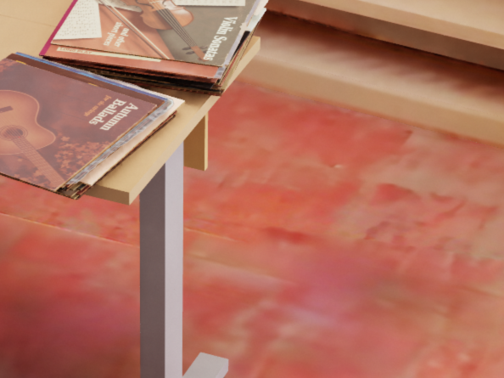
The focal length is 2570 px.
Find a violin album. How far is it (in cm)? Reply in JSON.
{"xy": [125, 24], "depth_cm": 457.7}
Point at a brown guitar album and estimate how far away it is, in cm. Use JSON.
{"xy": [25, 121], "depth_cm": 429.6}
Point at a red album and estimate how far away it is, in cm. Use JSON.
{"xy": [176, 65], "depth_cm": 445.8}
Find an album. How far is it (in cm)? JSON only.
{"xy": [84, 79], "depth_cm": 442.6}
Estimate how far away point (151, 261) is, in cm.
459.7
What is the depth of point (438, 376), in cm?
505.7
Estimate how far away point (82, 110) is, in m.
4.331
